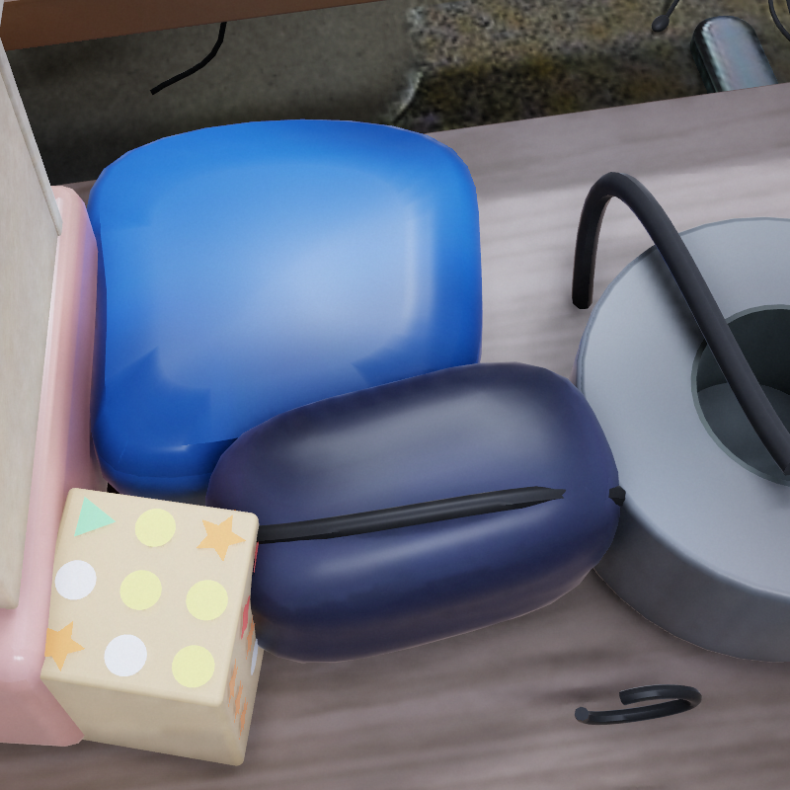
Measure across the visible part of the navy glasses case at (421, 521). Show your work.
Physical size ≈ 7.9 cm
Edges: (384, 384), (453, 636)
Size in the image = sqrt((453 - 384)^2 + (636 - 384)^2) = 261 px
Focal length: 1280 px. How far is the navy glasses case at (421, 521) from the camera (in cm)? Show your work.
Distance = focal length * physical size / size in the image = 1280 * 7.9 / 261 = 38.7 cm
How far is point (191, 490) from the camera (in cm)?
40.2
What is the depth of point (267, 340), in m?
0.40
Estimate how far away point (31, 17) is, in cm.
44.6
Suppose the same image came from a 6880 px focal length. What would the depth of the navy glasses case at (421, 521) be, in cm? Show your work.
Distance = focal length * physical size / size in the image = 6880 * 7.9 / 261 = 208.2 cm
